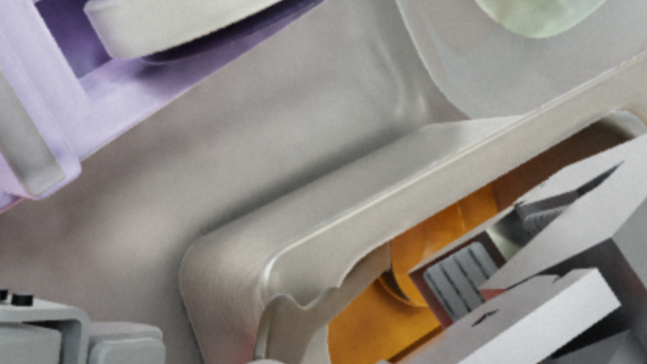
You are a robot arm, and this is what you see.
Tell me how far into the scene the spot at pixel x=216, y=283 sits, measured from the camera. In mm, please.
roughly 279 mm

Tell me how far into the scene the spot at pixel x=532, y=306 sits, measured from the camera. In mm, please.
roughly 72 mm

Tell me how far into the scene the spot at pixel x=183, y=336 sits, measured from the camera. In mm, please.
roughly 314 mm

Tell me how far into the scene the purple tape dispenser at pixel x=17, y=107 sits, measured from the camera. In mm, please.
roughly 189 mm

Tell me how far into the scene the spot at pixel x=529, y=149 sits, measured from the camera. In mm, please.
roughly 264 mm

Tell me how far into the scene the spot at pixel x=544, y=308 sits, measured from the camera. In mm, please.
roughly 70 mm

